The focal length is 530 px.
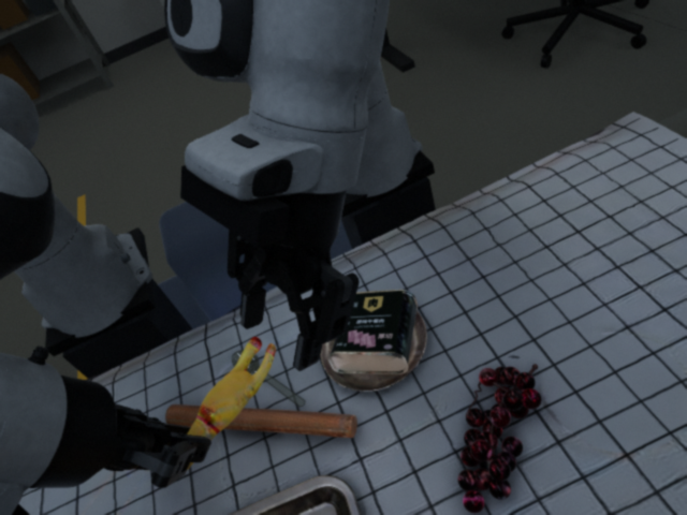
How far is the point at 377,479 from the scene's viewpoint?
55.4 centimetres

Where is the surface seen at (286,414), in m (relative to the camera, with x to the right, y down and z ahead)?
(-0.066, 0.181, 0.610)

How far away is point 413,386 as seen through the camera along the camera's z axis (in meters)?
0.62

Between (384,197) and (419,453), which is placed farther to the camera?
(384,197)

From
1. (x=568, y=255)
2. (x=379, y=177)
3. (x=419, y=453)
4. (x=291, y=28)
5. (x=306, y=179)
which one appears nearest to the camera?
(x=291, y=28)

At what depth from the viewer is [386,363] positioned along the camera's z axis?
0.62 m

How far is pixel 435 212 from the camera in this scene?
80.8 centimetres

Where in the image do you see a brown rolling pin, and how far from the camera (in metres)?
[296, 422], 0.599 metres

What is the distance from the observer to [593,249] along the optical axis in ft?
2.23

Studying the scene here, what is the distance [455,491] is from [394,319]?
19.5 cm

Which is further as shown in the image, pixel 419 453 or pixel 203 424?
pixel 419 453

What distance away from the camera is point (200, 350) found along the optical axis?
74.6 cm

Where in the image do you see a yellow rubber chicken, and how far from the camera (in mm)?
(237, 387), 510 mm

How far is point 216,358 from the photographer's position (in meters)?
0.73

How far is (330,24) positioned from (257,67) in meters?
0.06

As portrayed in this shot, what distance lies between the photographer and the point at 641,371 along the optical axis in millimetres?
556

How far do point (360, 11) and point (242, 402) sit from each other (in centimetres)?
35.9

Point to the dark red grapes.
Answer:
[501, 464]

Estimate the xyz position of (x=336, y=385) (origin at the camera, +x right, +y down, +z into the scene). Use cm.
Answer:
(-0.8, 15.6, 64.6)

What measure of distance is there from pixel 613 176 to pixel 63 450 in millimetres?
742
